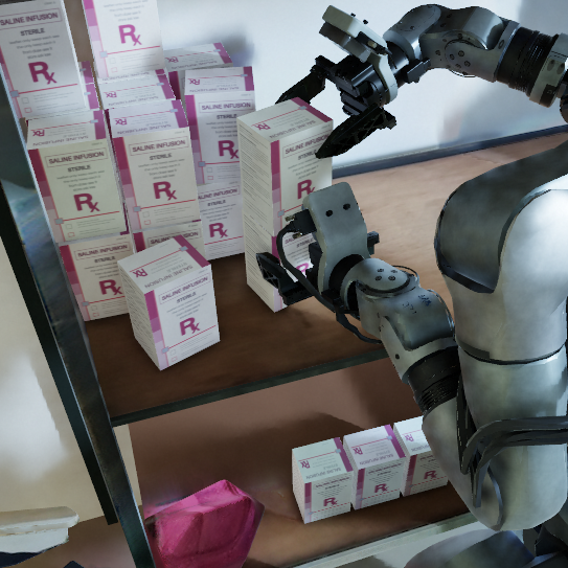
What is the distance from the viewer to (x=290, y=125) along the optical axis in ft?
2.196

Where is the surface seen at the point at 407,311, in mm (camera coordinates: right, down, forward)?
(100, 22, 557)

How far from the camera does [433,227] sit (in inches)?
35.85

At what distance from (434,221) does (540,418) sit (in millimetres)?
539

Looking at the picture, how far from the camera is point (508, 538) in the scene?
648 mm

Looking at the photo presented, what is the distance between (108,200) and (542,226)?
18.01 inches

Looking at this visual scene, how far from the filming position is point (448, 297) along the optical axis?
80.8 cm

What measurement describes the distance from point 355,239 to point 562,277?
276 millimetres

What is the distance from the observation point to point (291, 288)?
0.694 metres

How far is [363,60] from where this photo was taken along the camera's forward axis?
2.202 feet

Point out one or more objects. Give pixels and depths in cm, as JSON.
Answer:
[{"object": "pink pouch", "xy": [220, 534], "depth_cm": 91.5}]

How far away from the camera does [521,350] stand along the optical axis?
41.5 centimetres

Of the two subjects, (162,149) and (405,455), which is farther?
(405,455)

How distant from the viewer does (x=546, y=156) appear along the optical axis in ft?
1.400

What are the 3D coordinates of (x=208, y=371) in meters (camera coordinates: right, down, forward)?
(-0.080, 0.094, 0.729)

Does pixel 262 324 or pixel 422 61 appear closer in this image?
pixel 422 61

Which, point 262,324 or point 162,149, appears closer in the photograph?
point 162,149

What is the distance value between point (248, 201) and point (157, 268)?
126 mm
